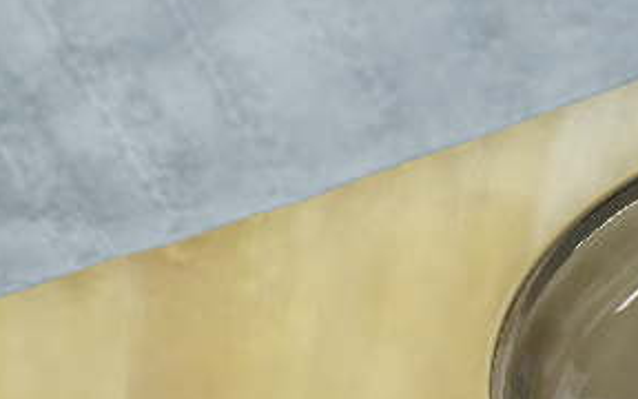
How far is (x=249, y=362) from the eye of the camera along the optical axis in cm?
30.4

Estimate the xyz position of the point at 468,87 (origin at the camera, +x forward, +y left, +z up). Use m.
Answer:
(0.252, -0.023, 0.017)

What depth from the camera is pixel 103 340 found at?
0.992 feet

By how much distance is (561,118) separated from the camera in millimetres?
265

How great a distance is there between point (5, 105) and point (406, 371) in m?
0.09

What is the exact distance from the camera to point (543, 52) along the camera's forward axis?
247 mm

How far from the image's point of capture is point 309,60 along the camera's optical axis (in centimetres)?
25.1

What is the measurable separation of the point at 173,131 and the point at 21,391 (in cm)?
7.6

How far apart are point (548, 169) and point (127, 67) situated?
0.07 m

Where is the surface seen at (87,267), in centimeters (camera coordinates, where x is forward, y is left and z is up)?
(28.2, 3.9, -1.1)

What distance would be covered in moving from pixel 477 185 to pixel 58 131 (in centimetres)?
6.8

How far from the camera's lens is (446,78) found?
25.1 centimetres

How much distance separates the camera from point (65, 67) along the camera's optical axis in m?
0.25

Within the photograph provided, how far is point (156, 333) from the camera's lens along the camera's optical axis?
301mm

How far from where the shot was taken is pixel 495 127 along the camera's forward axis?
258mm

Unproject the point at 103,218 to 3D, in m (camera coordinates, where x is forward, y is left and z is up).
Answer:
(0.273, 0.035, -0.003)
